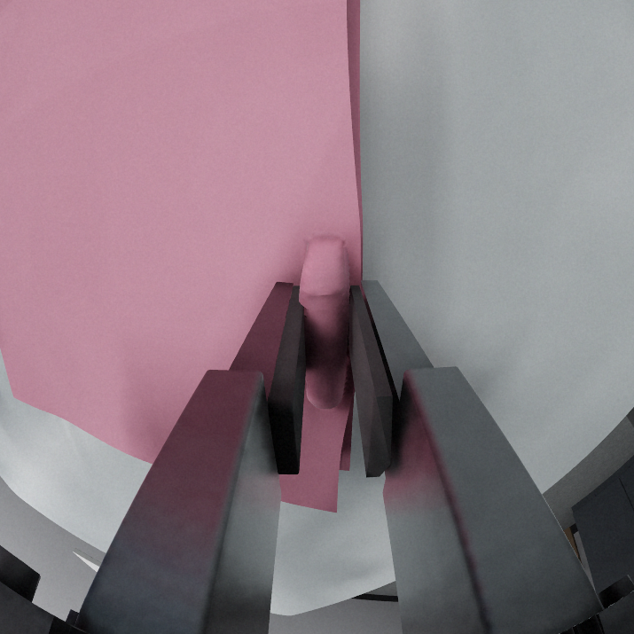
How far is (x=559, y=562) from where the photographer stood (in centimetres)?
1.3

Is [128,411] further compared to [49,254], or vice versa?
[128,411]

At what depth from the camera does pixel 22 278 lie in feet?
0.352

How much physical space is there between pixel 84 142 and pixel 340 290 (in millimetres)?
90

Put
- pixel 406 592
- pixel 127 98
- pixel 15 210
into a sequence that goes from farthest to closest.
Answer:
pixel 15 210 > pixel 127 98 > pixel 406 592

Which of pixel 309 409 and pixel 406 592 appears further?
pixel 309 409

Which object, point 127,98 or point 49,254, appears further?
point 49,254

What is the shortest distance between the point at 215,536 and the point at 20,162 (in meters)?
0.147

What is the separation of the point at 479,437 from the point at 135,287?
3.84 inches

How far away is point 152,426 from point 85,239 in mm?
76

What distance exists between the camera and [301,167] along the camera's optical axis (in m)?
0.063

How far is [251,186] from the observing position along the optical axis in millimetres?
68

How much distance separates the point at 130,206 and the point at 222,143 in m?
0.034

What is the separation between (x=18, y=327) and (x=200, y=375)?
5.04 inches

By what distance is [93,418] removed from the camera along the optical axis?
5.12 inches

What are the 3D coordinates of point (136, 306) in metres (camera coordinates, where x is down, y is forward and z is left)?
(-0.003, 0.093, 0.057)

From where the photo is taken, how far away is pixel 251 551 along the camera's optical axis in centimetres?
2.4

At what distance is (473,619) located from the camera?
1.2 centimetres

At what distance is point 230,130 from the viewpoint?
6.4cm

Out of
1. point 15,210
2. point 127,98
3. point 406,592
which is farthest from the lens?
point 15,210

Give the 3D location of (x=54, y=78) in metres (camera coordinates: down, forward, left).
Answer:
(-0.080, 0.064, 0.089)

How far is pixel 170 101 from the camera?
63 millimetres

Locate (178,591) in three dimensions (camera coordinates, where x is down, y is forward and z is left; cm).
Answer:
(1.6, 1.4, 0.8)
